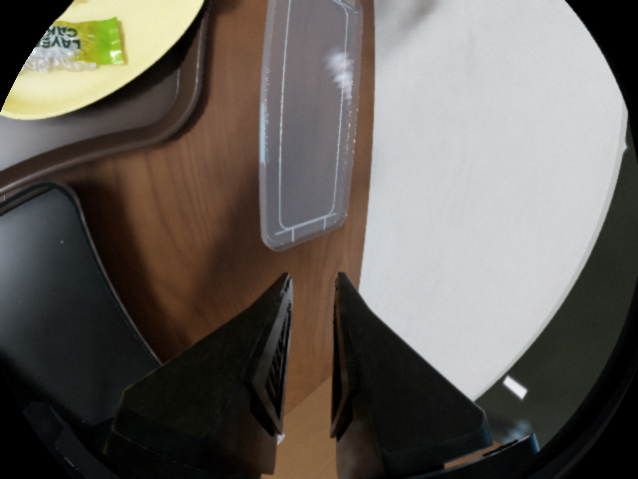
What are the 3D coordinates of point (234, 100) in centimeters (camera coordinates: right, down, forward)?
(-7.2, -11.9, 17.0)

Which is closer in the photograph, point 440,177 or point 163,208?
point 163,208

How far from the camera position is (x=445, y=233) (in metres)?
0.31

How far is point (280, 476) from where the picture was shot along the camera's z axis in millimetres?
335

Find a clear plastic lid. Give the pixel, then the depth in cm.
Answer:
[330,67], 22.2 cm

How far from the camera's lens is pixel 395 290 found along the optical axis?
0.42m

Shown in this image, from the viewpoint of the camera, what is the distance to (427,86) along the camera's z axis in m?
0.24

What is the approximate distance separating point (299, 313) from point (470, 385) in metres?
0.39

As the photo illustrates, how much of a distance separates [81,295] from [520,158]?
0.46 meters

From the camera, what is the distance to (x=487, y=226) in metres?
0.26

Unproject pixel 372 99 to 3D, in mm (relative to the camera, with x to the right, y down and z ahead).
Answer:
(79, -206, 300)

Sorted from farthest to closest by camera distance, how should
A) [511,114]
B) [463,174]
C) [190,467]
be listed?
1. [463,174]
2. [511,114]
3. [190,467]

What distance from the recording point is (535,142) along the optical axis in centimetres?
17.4

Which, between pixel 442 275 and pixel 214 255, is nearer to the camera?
pixel 214 255

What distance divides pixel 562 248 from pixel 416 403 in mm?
332

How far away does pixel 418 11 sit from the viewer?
0.624 ft

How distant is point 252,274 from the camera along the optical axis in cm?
26.0

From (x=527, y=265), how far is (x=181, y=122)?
1.333ft
